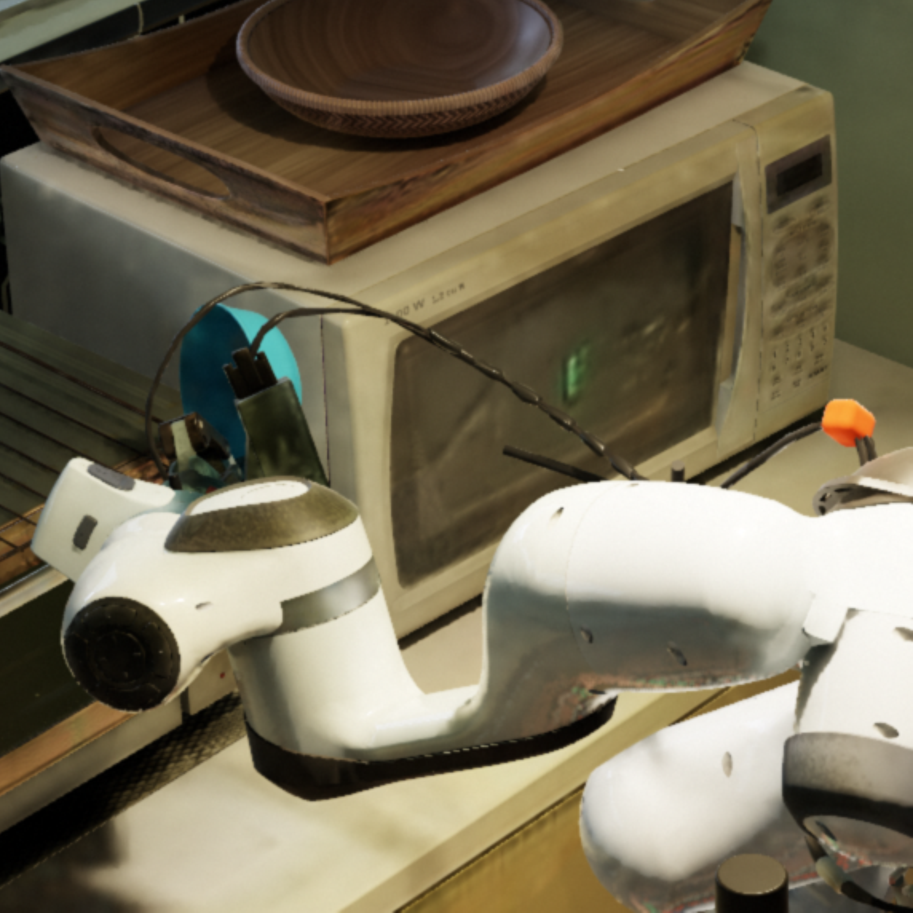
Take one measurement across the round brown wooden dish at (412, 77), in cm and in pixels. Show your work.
Physical span ≈ 24.5 cm
Edge pixels: (238, 54), (558, 54)
Apparent span = 558 − 238 = 320 px
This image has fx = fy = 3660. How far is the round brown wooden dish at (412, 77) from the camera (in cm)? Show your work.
Depth = focal length × physical span / apparent span = 3660 × 24.5 / 320 = 280.2 cm
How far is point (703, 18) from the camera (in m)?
2.903
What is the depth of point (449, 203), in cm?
268.6
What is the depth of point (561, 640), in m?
1.883
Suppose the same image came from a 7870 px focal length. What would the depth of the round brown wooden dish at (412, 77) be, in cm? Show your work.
Depth = focal length × physical span / apparent span = 7870 × 24.5 / 320 = 602.5 cm
